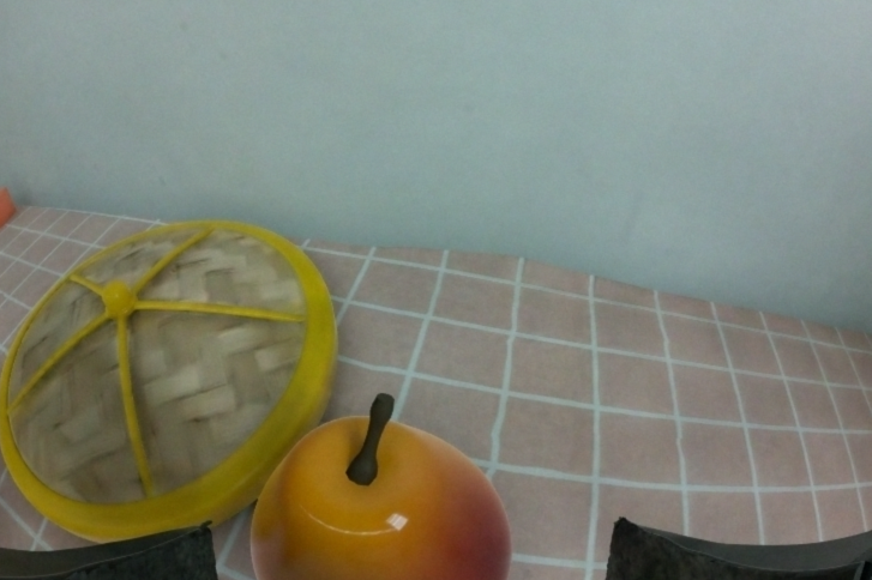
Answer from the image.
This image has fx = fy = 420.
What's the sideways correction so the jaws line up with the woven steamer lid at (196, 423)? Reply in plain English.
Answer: Roughly 9.0 cm to the left.
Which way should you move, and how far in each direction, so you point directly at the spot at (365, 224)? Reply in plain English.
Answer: Shift it 3.1 cm to the left and 13.4 cm up.
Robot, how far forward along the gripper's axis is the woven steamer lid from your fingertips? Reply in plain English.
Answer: Approx. 7.1 cm.
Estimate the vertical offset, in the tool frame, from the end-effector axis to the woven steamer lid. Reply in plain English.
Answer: A correction of 2.0 cm up.
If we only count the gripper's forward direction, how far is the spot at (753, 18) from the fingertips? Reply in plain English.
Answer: Close to 2.1 cm.
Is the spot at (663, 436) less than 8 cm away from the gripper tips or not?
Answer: No
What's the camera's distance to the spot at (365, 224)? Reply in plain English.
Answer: Estimated at 27.9 cm.
